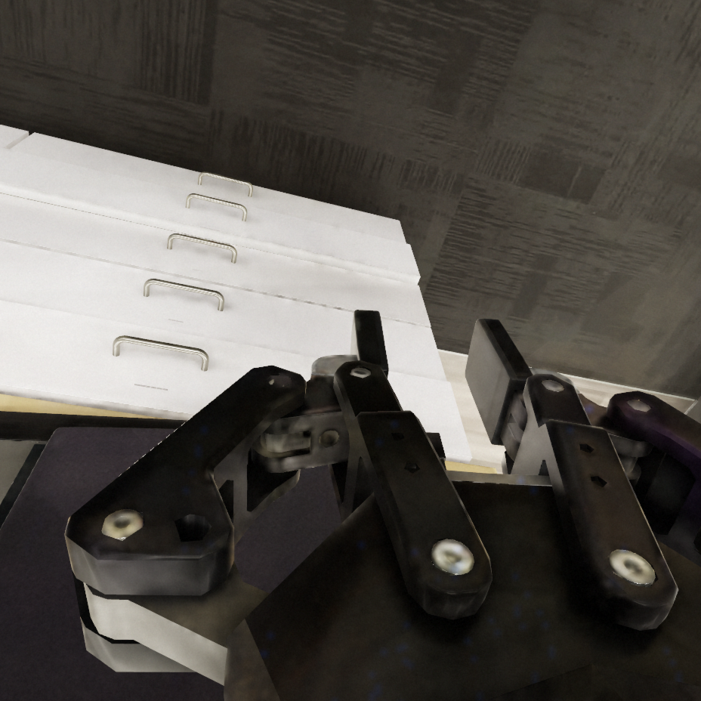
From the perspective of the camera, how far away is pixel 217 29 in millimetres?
1077

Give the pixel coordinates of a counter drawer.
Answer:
(248, 273)

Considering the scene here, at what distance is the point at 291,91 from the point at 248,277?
0.526m

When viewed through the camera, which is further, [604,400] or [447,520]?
[604,400]

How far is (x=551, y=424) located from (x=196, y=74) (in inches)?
48.26

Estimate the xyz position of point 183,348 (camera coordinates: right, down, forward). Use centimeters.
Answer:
(-19.3, -0.2, 62.6)

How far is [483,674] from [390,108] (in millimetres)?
1251

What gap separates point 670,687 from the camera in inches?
1.60

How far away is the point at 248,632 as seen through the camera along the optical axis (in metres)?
0.069

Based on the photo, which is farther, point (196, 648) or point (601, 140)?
point (601, 140)

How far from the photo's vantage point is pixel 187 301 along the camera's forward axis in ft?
2.489

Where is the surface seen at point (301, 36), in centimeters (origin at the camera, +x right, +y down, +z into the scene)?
(-9.9, -62.7, 109.1)

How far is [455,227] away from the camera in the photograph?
1361 mm

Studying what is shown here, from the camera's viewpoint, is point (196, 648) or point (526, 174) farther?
point (526, 174)

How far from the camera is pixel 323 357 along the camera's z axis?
14.0 cm

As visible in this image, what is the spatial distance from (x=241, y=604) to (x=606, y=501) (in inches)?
2.32

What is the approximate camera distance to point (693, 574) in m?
0.084

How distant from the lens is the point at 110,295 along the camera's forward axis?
28.38 inches
